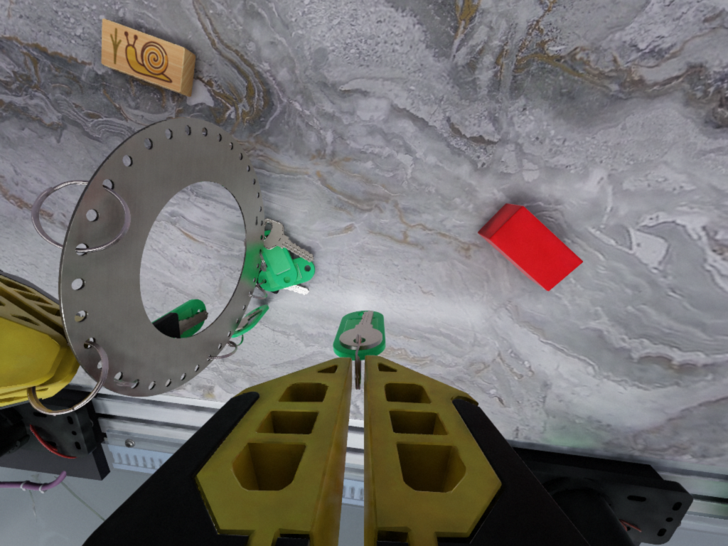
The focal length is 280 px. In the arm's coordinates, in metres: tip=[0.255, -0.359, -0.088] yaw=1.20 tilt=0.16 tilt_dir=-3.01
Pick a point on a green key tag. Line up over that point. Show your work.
Green key tag: at (355, 335)
Where the gripper would land: (360, 356)
Gap right in the image ≈ -0.003 m
Gap up in the image ≈ 0.002 m
Image right, in the arm's axes = (cos(yaw), sin(yaw)) = (cos(1.20), sin(1.20)) = (0.362, 0.932)
Image up, in the arm's axes = (-sin(yaw), cos(yaw)) = (-0.932, 0.362)
Move = gap right × image right + gap up × image up = -0.003 × (0.362, 0.932) + 0.002 × (-0.932, 0.362) = (-0.003, -0.002) m
Target = tip + move = (0.255, -0.359) + (-0.003, -0.002) = (0.252, -0.361) m
Length of the move = √((-0.003)² + (-0.002)²) = 0.004 m
Lined up before moving (within 0.02 m)? 0.004 < 0.02, so yes
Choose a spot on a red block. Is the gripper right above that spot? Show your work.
Red block: at (523, 236)
Where the gripper would land: (360, 356)
Gap right in the image ≈ 0.100 m
Gap up in the image ≈ 0.030 m
Image right, in the arm's axes = (cos(yaw), sin(yaw)) = (cos(1.20), sin(1.20)) = (0.362, 0.932)
Image up, in the arm's axes = (-sin(yaw), cos(yaw)) = (-0.932, 0.362)
Move = gap right × image right + gap up × image up = 0.100 × (0.362, 0.932) + 0.030 × (-0.932, 0.362) = (0.008, 0.104) m
Target = tip + move = (0.255, -0.359) + (0.008, 0.104) = (0.263, -0.255) m
Length of the move = √(0.008² + 0.104²) = 0.104 m
Lined up (within 0.02 m)? 0.104 ≥ 0.02, so no
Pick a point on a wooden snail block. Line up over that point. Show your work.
Wooden snail block: at (125, 54)
Where the gripper would land: (360, 356)
Gap right in the image ≈ -0.184 m
Gap up in the image ≈ 0.145 m
Image right, in the arm's axes = (cos(yaw), sin(yaw)) = (cos(1.20), sin(1.20)) = (0.362, 0.932)
Image up, in the arm's axes = (-sin(yaw), cos(yaw)) = (-0.932, 0.362)
Move = gap right × image right + gap up × image up = -0.184 × (0.362, 0.932) + 0.145 × (-0.932, 0.362) = (-0.202, -0.119) m
Target = tip + move = (0.255, -0.359) + (-0.202, -0.119) = (0.053, -0.478) m
Length of the move = √((-0.202)² + (-0.119)²) = 0.234 m
Lined up before moving (within 0.02 m)? 0.234 ≥ 0.02, so no
